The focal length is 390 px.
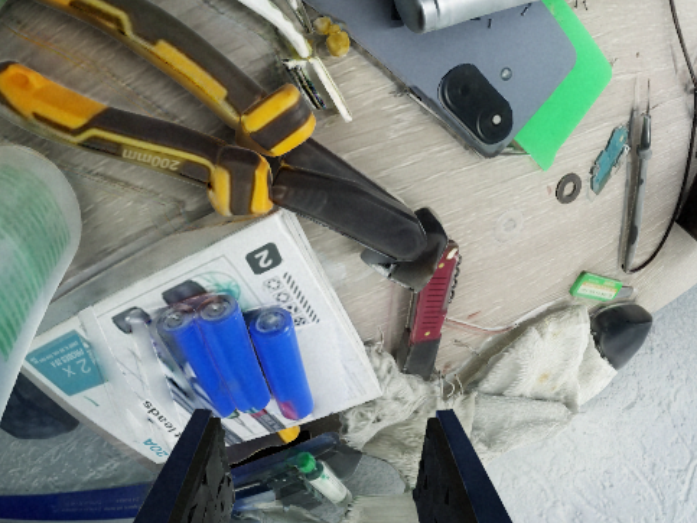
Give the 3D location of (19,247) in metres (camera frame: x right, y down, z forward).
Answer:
(-0.108, -0.004, 0.097)

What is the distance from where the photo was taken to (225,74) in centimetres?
11.3

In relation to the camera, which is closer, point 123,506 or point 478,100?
point 478,100

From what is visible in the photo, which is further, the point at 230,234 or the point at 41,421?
the point at 41,421

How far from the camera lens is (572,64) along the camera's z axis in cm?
15.0

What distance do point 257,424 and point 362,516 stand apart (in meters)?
0.11

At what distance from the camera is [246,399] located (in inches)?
6.84

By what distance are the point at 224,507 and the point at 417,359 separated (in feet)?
0.57

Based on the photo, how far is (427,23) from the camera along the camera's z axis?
112 millimetres

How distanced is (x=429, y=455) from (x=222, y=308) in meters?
0.10

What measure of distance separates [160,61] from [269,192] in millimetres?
60

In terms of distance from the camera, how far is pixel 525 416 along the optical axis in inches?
9.31

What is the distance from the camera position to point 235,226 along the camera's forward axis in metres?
0.14

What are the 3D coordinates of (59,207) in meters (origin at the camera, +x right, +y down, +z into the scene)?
(-0.115, -0.022, 0.126)

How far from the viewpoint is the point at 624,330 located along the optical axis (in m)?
0.25

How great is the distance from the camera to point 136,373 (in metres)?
0.17

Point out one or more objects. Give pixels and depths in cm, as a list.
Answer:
- white cloth (569,367): 25.2 cm

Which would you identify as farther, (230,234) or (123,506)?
(123,506)
